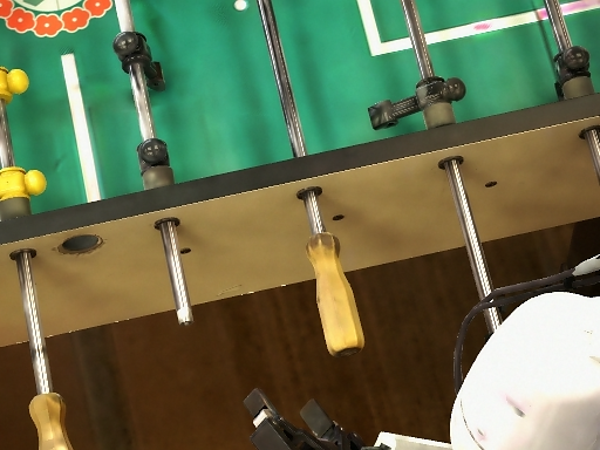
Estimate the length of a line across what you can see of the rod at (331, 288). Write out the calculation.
Physical size: about 18.0 cm
Opposite edges: (307, 191), (349, 356)
Size in pixels = sqrt((349 - 307)^2 + (356 - 191)^2) = 170 px
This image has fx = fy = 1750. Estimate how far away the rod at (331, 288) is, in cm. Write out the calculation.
Distance from the camera = focal length * physical size / size in pixels = 1750 * 18.0 / 170 = 185.3 cm
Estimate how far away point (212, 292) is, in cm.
200.8
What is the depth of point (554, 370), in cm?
118.1
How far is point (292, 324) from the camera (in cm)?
261.5
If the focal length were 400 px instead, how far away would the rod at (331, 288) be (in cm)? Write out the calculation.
Distance from the camera = focal length * physical size / size in pixels = 400 * 18.0 / 170 = 42.4 cm
